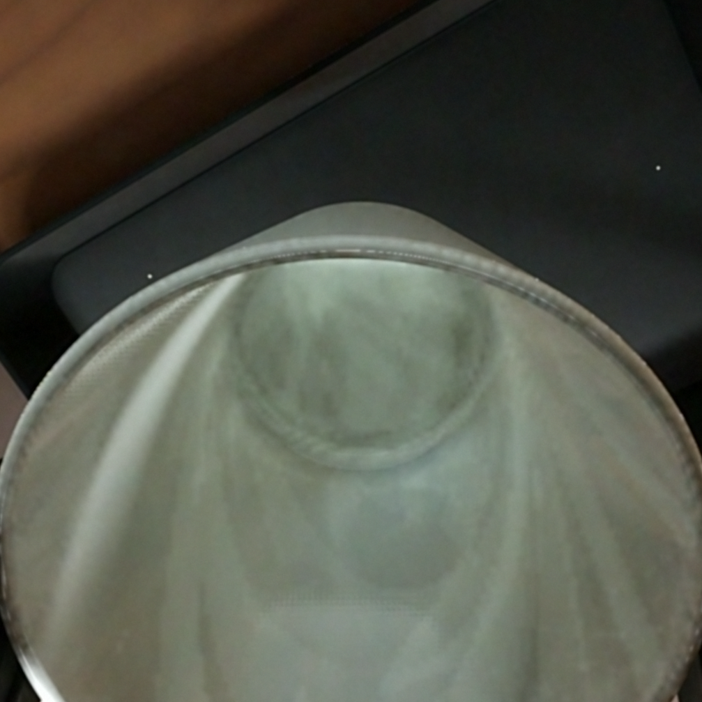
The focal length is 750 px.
Please estimate how far the spot at pixel x=438, y=459 lies from the spot at pixel x=212, y=261. (Unit: cm)
9.8
checking depth order, the spot at pixel x=419, y=67 or the spot at pixel x=212, y=261 nearer the camera?
spot at pixel x=212, y=261
What distance is the spot at pixel x=493, y=688 from the camera at, in cm?
10.3
Can you tell if the spot at pixel x=336, y=275 is more than 24 centimetres away from the camera? Reply YES or NO.
NO
When you look at this picture and think about how far things are from the camera, which would you say is nearer, the spot at pixel x=156, y=44 or the spot at pixel x=438, y=459?
spot at pixel x=438, y=459
Quick sanity check: the spot at pixel x=218, y=21 more than 40 centimetres out from the camera? Reply YES or NO.
NO
